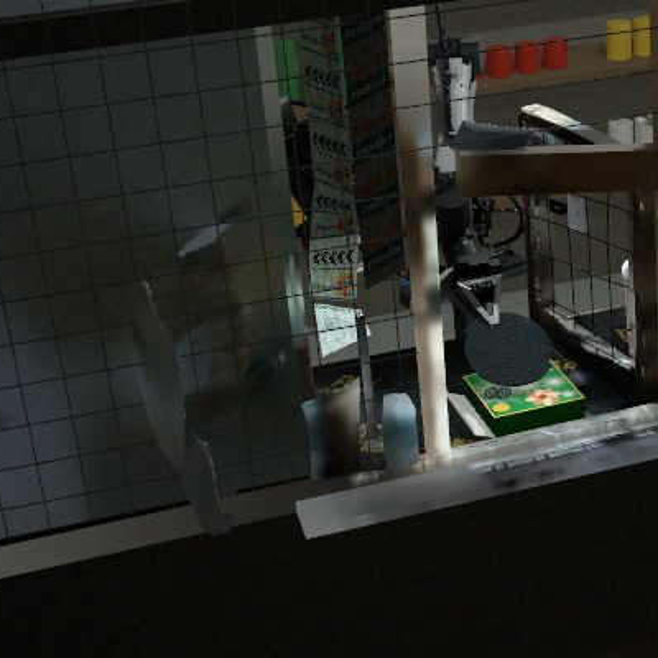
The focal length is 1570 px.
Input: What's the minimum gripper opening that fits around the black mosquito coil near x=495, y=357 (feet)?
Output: 0.4 ft
